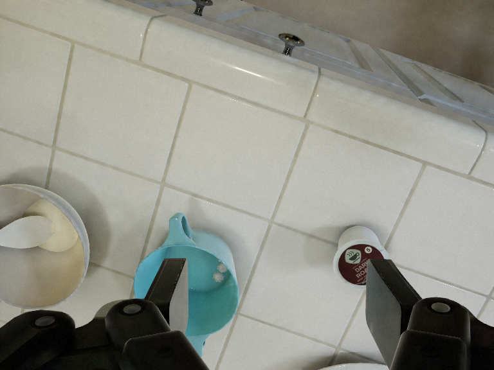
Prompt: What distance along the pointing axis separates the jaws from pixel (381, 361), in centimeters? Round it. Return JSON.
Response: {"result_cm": 35}

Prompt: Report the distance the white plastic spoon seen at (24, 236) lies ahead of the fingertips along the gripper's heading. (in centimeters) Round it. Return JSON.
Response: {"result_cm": 35}

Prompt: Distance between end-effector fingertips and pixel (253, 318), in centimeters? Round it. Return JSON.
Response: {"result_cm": 40}

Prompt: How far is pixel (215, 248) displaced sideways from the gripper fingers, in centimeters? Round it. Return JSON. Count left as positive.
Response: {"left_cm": 4}

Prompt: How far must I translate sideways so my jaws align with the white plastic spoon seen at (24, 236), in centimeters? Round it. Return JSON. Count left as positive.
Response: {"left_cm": 23}

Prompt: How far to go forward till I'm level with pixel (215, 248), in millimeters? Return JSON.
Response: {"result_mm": 301}

